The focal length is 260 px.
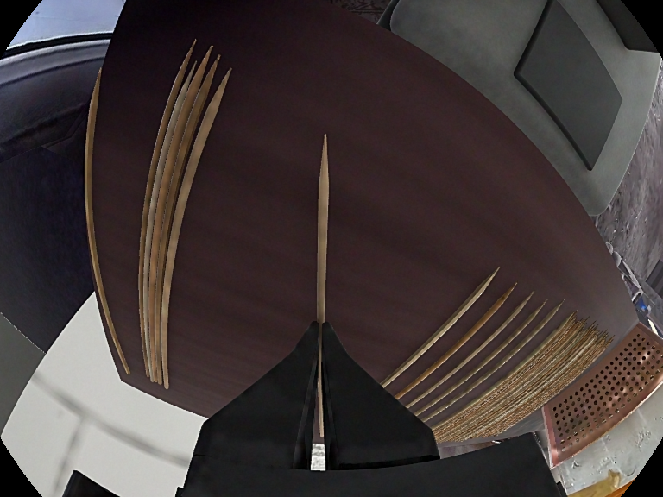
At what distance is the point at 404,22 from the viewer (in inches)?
7.34

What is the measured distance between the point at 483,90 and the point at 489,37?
63 mm

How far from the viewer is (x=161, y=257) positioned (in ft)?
0.343

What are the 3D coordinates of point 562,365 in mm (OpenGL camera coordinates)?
(246, -125, -183)

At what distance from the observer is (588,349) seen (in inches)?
6.98

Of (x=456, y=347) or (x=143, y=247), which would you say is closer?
(x=143, y=247)

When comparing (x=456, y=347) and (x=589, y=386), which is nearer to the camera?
(x=456, y=347)

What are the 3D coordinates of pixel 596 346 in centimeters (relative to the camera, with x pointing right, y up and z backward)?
(30.8, -11.4, -17.7)

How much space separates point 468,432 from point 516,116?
397 millimetres

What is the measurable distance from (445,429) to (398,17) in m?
0.447

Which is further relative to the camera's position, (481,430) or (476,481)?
(481,430)

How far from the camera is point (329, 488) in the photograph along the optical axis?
1.19 inches

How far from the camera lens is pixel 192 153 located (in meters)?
0.082

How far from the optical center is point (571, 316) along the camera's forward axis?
14.0 cm

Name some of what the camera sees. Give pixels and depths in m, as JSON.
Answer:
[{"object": "bamboo stick", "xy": [180, 204], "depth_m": 0.092}, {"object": "pointed wooden stick", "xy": [177, 132], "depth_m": 0.077}, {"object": "pinkish perforated basket", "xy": [547, 408], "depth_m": 0.248}]

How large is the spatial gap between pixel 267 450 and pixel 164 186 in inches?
3.81

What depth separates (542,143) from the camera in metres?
0.241

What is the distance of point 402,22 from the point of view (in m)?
0.188
